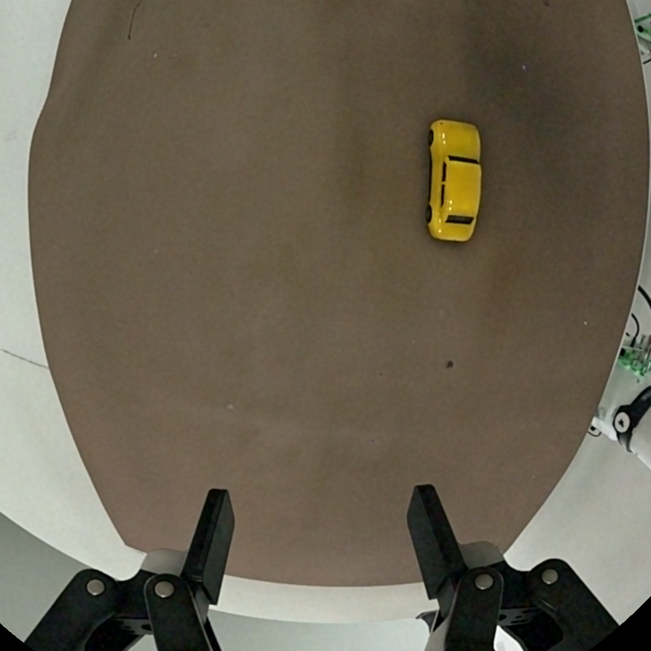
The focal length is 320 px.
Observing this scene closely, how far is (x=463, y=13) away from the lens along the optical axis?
191mm

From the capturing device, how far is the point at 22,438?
403 millimetres

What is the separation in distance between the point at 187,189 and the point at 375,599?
864 millimetres

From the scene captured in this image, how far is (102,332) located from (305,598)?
694 millimetres

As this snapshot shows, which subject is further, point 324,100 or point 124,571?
point 124,571

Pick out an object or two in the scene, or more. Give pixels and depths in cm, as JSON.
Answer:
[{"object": "yellow toy car", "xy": [450, 150], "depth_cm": 22.6}]

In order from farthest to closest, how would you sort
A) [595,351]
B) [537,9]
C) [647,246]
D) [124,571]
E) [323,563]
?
[647,246] → [124,571] → [323,563] → [595,351] → [537,9]

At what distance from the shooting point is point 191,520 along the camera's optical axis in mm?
436

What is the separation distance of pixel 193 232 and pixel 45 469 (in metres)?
0.594

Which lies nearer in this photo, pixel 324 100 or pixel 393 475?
pixel 324 100

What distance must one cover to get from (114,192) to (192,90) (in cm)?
12.9

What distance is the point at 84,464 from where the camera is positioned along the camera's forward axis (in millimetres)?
404

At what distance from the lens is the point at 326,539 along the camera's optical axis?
446 millimetres

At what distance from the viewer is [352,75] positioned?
0.223 metres

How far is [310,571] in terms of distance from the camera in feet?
1.622

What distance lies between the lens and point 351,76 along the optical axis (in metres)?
0.223

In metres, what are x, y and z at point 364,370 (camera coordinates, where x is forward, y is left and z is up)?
(0.327, -0.040, -0.046)

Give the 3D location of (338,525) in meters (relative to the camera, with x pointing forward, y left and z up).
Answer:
(0.429, -0.022, -0.304)
